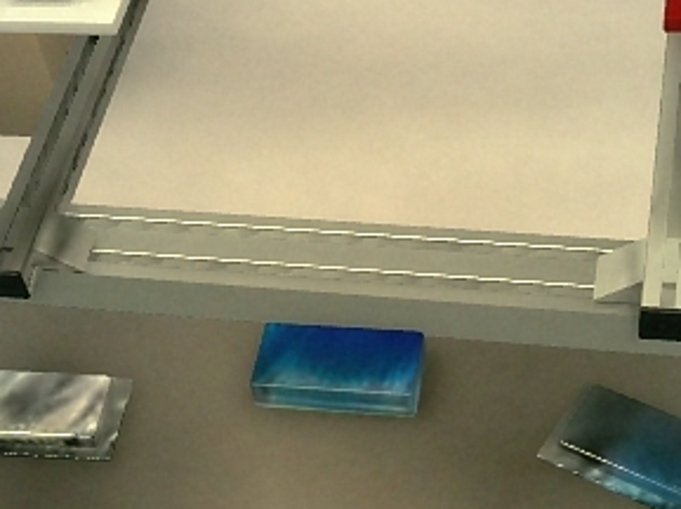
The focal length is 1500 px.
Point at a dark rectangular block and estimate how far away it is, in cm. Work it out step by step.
Location: (677, 453)
Opposite edges: (637, 501), (675, 415)
Size in the image = sqrt((675 - 637)^2 + (501 - 415)^2) = 94 px
Physical size: about 5.4 cm
Distance = focal length * physical size / size in the image = 1500 * 5.4 / 94 = 86.2 cm
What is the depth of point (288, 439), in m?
0.867
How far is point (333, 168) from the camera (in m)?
2.072
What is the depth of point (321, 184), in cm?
205.7
